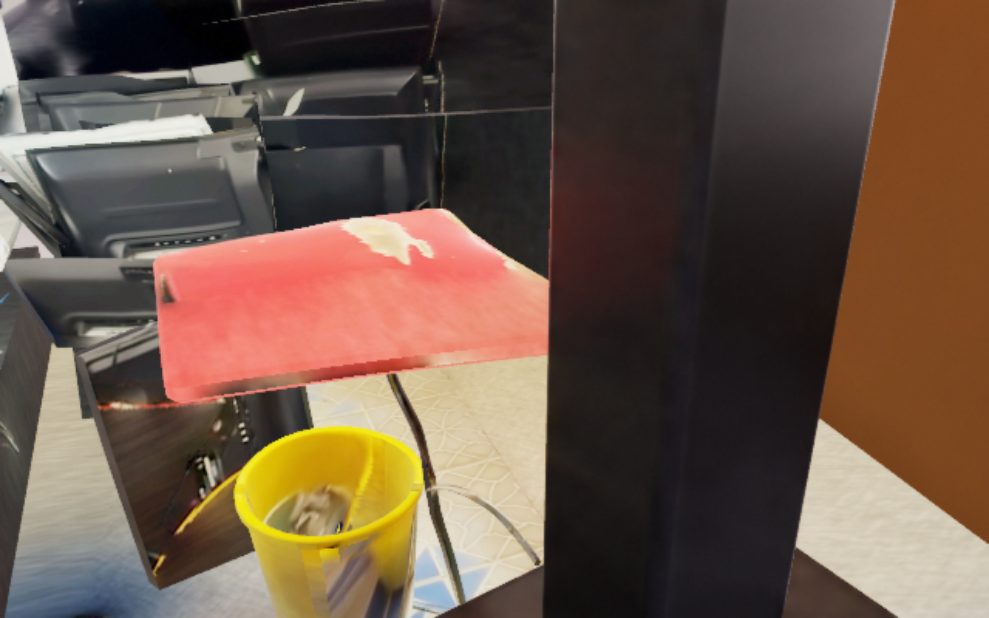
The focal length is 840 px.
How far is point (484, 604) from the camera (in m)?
1.055
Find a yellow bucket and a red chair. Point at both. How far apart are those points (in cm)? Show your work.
Yellow bucket: pixel (311, 492), depth ≈ 151.3 cm
Red chair: pixel (227, 311), depth ≈ 87.4 cm
Gap in the image plane ≈ 33.2 cm
Depth gap = 151.3 - 87.4 = 63.9 cm
Distance = sqrt(gap in the image plane^2 + depth gap^2) = sqrt(33.2^2 + 63.9^2) = 72.0 cm
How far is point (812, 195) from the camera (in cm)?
56.8
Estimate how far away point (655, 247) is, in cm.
54.1
